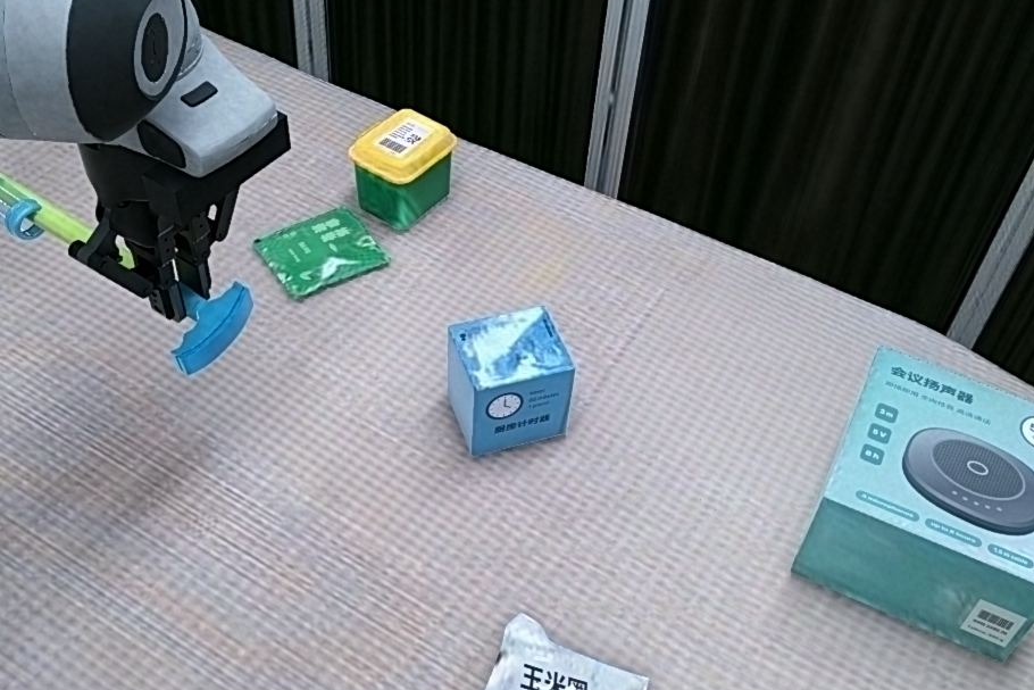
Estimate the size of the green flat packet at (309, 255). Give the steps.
Actual size ≈ 9.5 cm
Edge pixels: (272, 270), (368, 232)
Apparent size = sqrt((368 - 272)^2 + (270 - 232)^2) = 103 px
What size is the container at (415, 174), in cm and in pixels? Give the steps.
Actual size ≈ 11.0 cm
Edge pixels: (357, 202), (448, 129)
Apparent size = sqrt((448 - 357)^2 + (202 - 129)^2) = 117 px
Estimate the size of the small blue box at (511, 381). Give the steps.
Actual size ≈ 10.5 cm
Edge pixels: (495, 316), (527, 443)
Apparent size = sqrt((527 - 495)^2 + (443 - 316)^2) = 131 px
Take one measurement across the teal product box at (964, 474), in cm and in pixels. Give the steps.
Actual size ≈ 18.7 cm
Edge pixels: (909, 621), (997, 388)
Apparent size = sqrt((997 - 909)^2 + (621 - 388)^2) = 249 px
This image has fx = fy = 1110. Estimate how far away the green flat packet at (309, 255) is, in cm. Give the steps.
Depth = focal length * actual size / apparent size = 1110 * 9.5 / 103 = 102.4 cm
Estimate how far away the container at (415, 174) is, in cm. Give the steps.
Depth = focal length * actual size / apparent size = 1110 * 11.0 / 117 = 104.4 cm
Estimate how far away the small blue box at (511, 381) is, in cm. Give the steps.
Depth = focal length * actual size / apparent size = 1110 * 10.5 / 131 = 89.0 cm
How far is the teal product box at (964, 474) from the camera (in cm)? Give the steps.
Depth = focal length * actual size / apparent size = 1110 * 18.7 / 249 = 83.4 cm
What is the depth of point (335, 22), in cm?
176.3
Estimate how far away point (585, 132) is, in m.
1.532
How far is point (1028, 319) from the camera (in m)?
1.566
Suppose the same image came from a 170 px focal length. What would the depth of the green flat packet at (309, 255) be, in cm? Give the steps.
Depth = focal length * actual size / apparent size = 170 * 9.5 / 103 = 15.7 cm
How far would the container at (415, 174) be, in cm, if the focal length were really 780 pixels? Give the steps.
Depth = focal length * actual size / apparent size = 780 * 11.0 / 117 = 73.3 cm
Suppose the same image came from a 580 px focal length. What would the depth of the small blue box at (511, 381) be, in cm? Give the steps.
Depth = focal length * actual size / apparent size = 580 * 10.5 / 131 = 46.5 cm
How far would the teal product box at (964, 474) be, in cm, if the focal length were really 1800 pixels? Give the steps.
Depth = focal length * actual size / apparent size = 1800 * 18.7 / 249 = 135.2 cm
